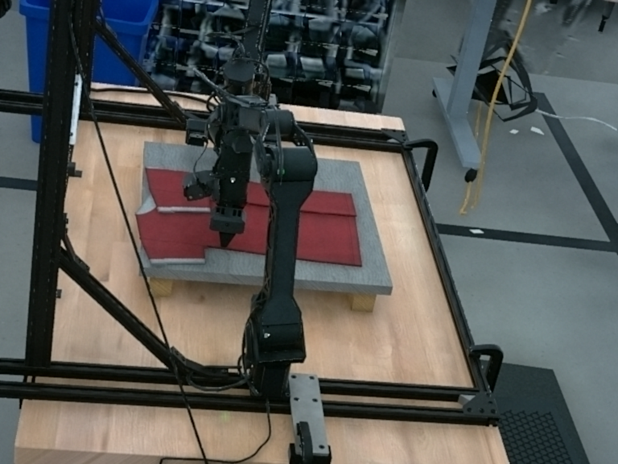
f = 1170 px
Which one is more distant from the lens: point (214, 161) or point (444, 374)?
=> Point (214, 161).
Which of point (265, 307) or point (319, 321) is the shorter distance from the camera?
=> Point (265, 307).
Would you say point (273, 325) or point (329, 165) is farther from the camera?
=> Point (329, 165).
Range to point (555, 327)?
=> About 12.1ft.
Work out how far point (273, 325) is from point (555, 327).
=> About 6.8ft.
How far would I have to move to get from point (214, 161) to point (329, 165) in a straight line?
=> About 0.8ft.
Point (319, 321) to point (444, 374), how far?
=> About 0.8ft.
